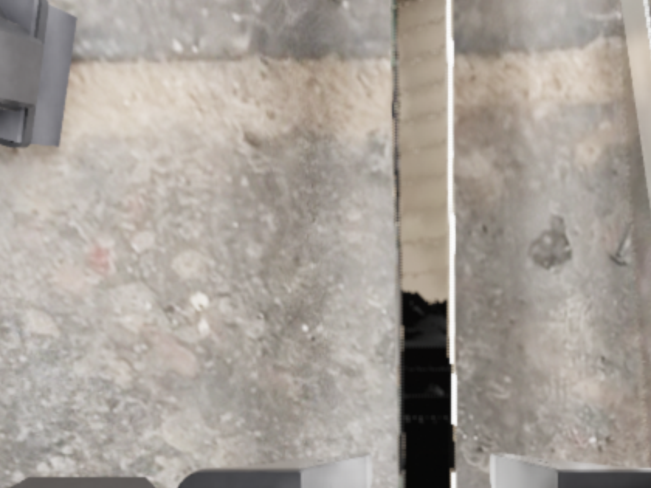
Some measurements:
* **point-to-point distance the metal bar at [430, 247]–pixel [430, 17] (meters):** 0.078
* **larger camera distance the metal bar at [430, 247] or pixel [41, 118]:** pixel [41, 118]
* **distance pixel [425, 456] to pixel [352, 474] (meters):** 0.034
